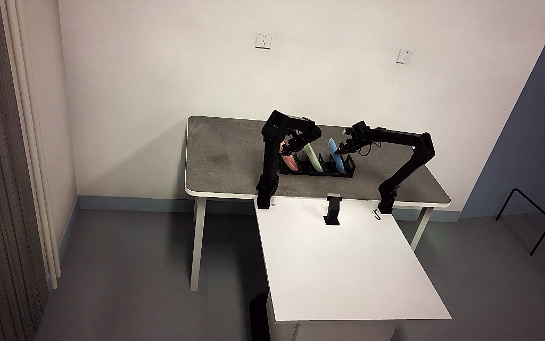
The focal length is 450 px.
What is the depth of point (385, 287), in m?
1.728
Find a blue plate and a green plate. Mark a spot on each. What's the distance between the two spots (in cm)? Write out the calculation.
Blue plate: pixel (331, 144), depth ≈ 230.0 cm
Green plate: pixel (311, 155), depth ≈ 224.4 cm
Difference across the image ≈ 12.2 cm
Depth difference = 230.0 − 224.4 = 5.6 cm
Total distance = √(difference across the image² + depth difference²) = √(12.2² + 5.6²) = 13.4 cm
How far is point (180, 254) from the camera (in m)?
2.753
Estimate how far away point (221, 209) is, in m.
3.123
